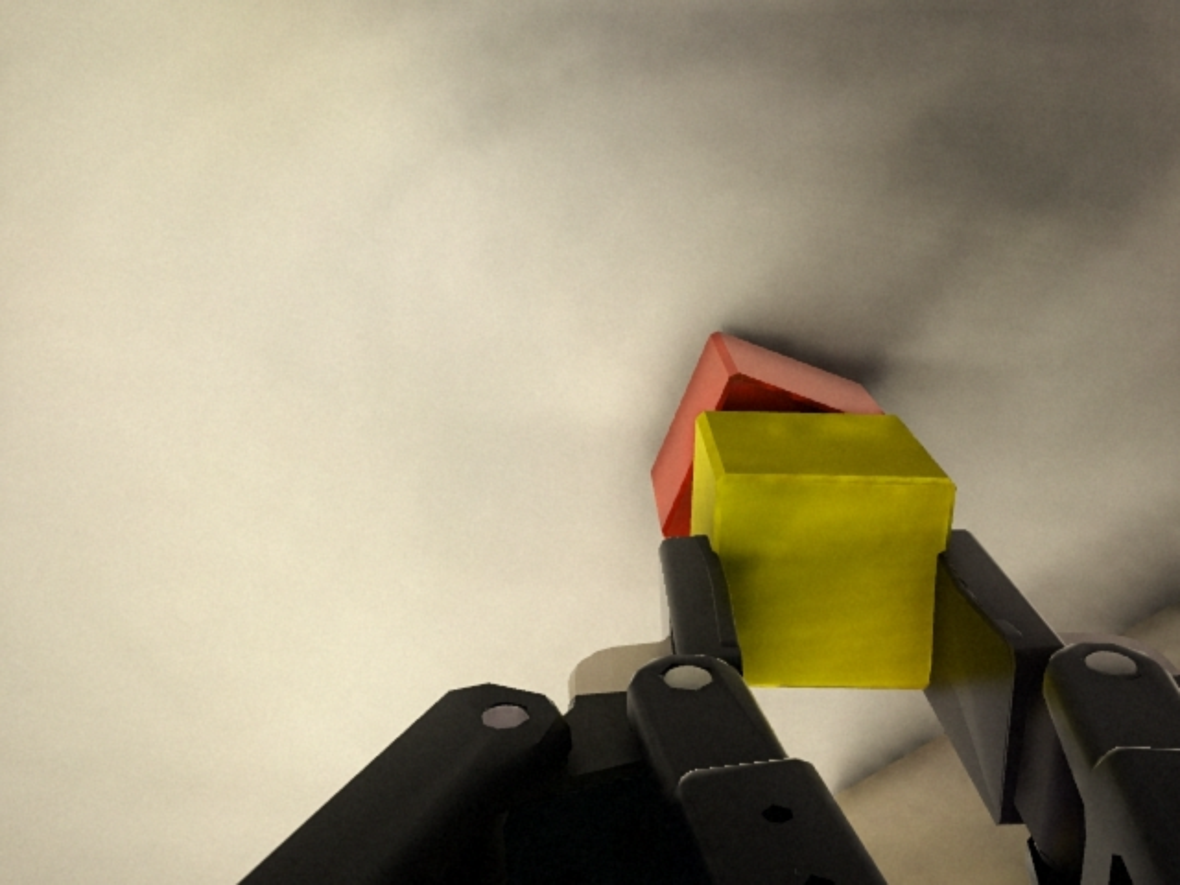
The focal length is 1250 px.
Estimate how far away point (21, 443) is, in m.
0.22
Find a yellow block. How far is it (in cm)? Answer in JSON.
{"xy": [810, 592], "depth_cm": 16.0}
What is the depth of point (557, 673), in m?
0.24
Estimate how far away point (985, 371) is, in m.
0.22
